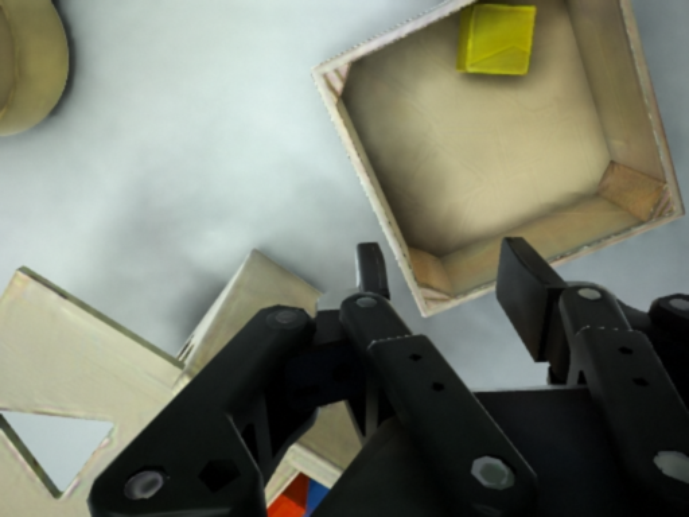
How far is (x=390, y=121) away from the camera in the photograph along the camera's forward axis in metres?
0.292

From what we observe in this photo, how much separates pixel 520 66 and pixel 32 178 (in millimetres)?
275

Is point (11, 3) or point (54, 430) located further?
point (54, 430)

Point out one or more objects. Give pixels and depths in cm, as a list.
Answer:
- yellow block [481,35]: 25.0 cm

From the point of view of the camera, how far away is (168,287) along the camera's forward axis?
33.4 cm

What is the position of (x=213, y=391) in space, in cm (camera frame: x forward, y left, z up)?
(9.3, 2.3, -2.3)

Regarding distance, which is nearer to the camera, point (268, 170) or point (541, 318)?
point (541, 318)

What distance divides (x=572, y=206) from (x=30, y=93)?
28.8cm

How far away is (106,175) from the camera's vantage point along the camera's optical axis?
1.018 ft

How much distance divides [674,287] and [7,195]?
1.329 ft

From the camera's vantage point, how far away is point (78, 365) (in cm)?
20.3

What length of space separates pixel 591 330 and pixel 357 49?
16.7 centimetres

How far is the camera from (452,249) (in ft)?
1.038

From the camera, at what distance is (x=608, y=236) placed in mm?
254

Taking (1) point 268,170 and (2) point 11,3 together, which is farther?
(1) point 268,170

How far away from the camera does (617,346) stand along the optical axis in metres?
0.096

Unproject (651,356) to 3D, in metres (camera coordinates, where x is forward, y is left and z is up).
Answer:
(0.094, -0.054, -0.017)

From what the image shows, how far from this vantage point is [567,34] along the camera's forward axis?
0.902 ft
